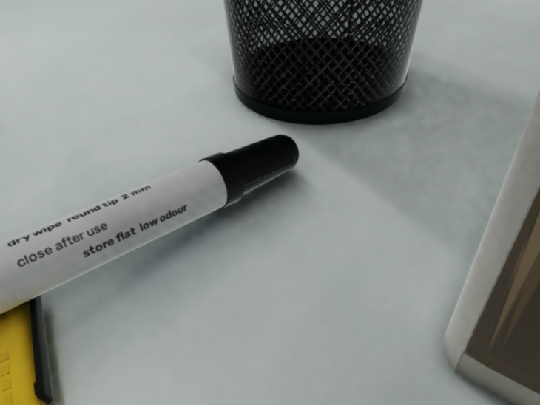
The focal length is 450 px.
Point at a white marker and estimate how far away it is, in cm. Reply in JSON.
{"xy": [108, 230], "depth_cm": 11.2}
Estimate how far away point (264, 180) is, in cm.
14.4
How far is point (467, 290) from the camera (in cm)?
8.9
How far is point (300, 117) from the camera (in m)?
0.18
